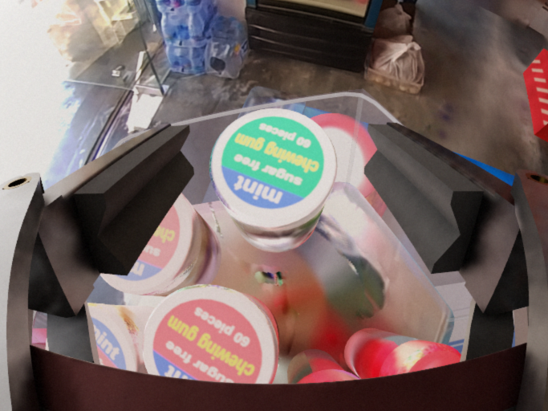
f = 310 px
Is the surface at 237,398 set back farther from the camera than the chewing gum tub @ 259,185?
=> no
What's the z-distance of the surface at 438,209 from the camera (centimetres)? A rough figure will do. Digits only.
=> 6
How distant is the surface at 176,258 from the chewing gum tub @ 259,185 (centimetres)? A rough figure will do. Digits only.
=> 4
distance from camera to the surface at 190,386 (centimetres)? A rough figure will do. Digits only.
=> 2
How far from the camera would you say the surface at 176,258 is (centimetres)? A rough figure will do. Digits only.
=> 12
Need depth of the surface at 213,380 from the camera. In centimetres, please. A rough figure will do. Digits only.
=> 10
